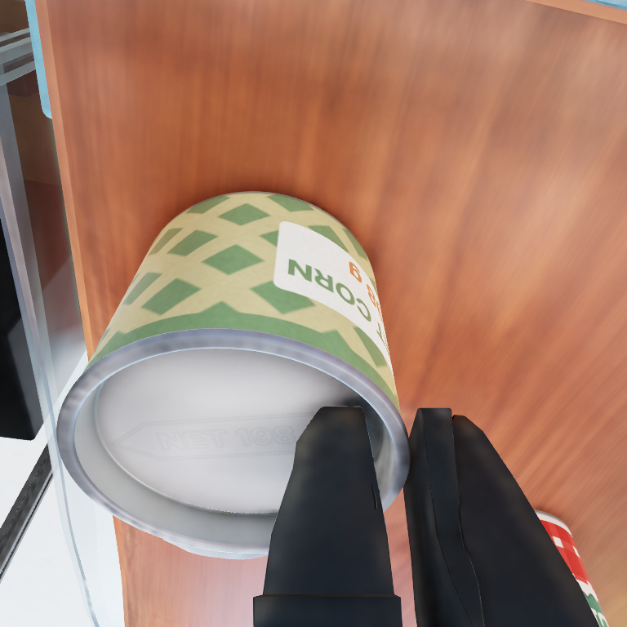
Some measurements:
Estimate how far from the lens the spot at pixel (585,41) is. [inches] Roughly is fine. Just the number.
4
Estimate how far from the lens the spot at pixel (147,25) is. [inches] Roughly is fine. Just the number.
4
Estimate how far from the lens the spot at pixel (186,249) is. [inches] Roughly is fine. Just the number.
4
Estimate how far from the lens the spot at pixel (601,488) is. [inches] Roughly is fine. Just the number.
8
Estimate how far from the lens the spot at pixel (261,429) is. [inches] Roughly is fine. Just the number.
4
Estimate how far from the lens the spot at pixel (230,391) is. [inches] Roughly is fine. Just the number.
4
